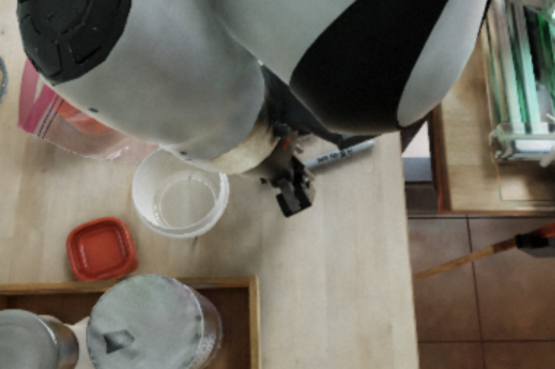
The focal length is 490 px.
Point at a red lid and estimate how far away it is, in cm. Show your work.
Pixel: (88, 258)
Edge pixels: (68, 258), (134, 242)
Size in the image = √((134 - 68)² + (258 - 242)²) = 68 px
Actual size ≈ 6.8 cm
Depth = focal length · actual size / size in the image = 490 · 6.8 / 68 = 49.0 cm
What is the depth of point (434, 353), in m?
1.370
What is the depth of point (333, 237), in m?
0.537
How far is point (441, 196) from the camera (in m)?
0.612
